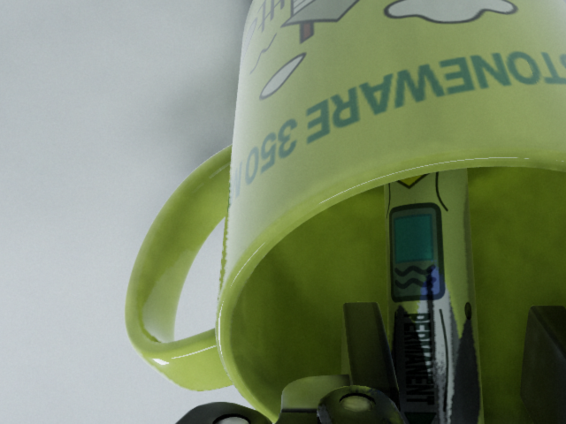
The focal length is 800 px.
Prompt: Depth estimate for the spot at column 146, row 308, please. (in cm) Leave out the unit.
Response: 19.3

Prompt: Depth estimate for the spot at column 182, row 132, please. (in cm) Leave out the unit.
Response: 23.0

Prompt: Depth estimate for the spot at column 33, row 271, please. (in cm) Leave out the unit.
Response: 27.0

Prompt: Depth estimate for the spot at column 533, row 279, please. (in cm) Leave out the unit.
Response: 19.0

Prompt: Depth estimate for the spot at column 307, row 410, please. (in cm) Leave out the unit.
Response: 12.7

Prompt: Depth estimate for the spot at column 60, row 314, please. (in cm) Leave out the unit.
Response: 28.6

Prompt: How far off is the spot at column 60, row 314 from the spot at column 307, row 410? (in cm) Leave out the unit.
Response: 17.9

